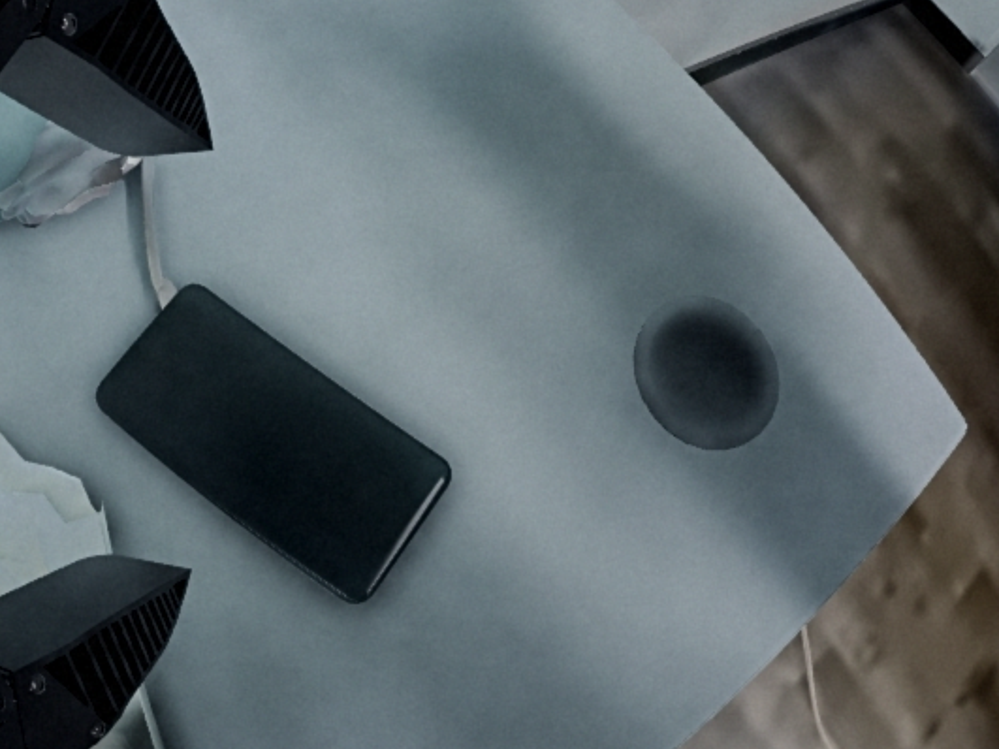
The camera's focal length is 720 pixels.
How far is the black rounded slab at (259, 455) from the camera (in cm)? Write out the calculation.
Actual size ≈ 6.4 cm
Edges: (220, 511), (321, 370)
Size in the image = √((321 - 220)² + (511 - 370)²) = 173 px
Depth = focal length × actual size / size in the image = 720 × 6.4 / 173 = 26.6 cm
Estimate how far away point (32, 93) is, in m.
0.11
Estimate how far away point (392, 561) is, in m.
0.24
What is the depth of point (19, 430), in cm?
24.1
